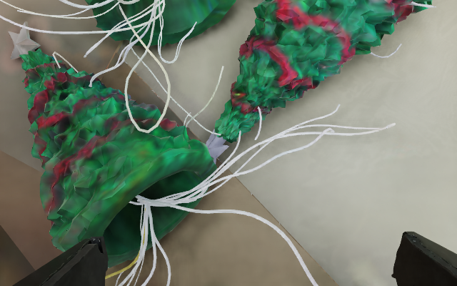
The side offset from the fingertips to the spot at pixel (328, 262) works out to 6.3 cm to the right.
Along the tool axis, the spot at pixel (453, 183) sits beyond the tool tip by 13.0 cm.
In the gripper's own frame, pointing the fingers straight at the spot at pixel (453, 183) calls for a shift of 14.5 cm to the right and 6.7 cm down.
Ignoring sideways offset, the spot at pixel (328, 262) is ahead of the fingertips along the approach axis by 10.9 cm.
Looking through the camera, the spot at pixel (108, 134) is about 19.6 cm away.
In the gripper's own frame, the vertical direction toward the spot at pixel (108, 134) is down.
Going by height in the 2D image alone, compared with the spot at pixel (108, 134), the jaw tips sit lower.
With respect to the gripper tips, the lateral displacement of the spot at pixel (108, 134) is 7.2 cm to the left.
